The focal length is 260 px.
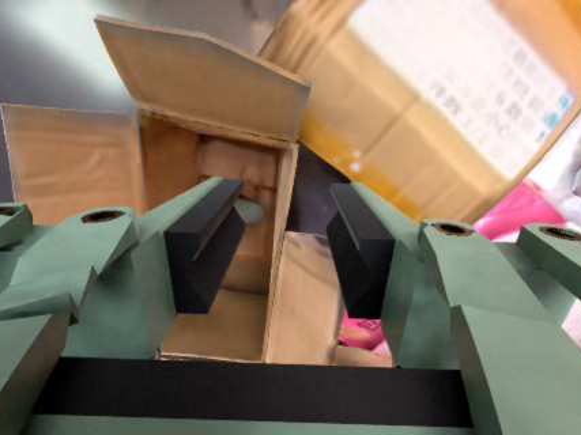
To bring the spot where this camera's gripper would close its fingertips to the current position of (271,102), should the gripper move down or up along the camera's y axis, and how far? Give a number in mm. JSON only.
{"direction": "up", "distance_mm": 49}

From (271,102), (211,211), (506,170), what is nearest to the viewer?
(211,211)

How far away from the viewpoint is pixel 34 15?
0.762 ft

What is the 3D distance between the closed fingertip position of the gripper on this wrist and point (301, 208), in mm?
181

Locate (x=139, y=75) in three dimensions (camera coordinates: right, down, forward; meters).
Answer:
(-0.070, -0.066, 0.121)

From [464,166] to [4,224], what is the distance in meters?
0.176

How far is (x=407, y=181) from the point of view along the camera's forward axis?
149 mm

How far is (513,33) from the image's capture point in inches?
5.69

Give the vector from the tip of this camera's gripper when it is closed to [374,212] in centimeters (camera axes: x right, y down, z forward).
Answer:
(2.4, 0.3, -3.5)

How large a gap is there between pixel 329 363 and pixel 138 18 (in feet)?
1.040

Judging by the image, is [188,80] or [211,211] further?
[188,80]

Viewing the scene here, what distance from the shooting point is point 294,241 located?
0.534ft

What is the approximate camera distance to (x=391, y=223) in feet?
0.198

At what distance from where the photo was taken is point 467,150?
141mm

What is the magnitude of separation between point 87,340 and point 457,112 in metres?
0.177

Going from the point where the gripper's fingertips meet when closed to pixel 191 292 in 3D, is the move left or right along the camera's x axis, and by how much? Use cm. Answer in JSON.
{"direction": "left", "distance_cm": 2.1}

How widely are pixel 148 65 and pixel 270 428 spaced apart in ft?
0.462

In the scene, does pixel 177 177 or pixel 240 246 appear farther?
pixel 240 246

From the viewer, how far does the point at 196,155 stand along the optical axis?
0.808 feet

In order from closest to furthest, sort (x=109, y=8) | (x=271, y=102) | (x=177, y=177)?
1. (x=271, y=102)
2. (x=177, y=177)
3. (x=109, y=8)

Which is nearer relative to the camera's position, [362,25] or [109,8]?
[362,25]

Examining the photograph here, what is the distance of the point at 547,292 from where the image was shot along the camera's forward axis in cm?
4.4

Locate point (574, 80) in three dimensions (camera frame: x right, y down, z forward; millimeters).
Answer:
(170, -81, 152)

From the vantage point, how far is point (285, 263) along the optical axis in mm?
175

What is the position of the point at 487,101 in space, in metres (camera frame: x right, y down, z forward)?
(0.109, -0.064, 0.140)

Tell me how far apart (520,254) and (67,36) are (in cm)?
35.2
